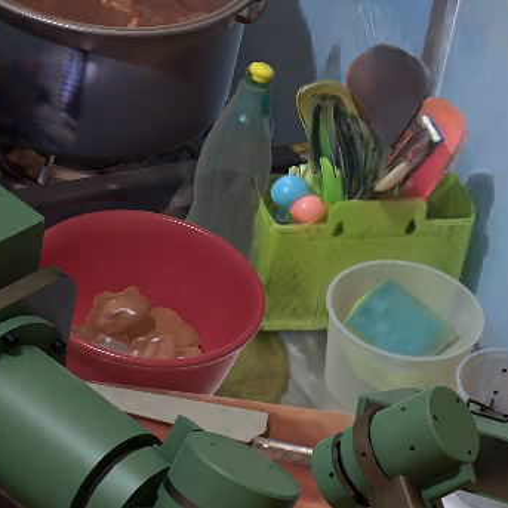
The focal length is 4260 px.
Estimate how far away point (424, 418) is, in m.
2.631
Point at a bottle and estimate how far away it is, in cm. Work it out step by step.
Position in the image: (233, 214)
Edges: (198, 160), (269, 176)
Apparent span = √((269 - 198)² + (176 - 160)²) = 73 px
Real span ≈ 6.0 cm
Distance from the camera = focal length × real span / apparent span = 4260 × 6.0 / 73 = 350.1 cm
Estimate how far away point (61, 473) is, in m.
2.818
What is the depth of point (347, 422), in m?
3.443
